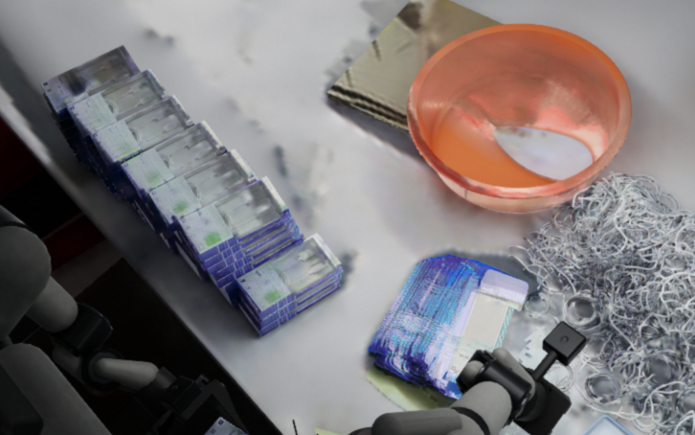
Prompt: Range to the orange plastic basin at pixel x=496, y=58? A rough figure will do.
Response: I'd estimate 1.9 m.

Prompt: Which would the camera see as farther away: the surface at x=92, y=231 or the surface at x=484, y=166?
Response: The surface at x=92, y=231, by depth.

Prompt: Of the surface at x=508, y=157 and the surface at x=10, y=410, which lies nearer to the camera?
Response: The surface at x=10, y=410 is nearer the lens.

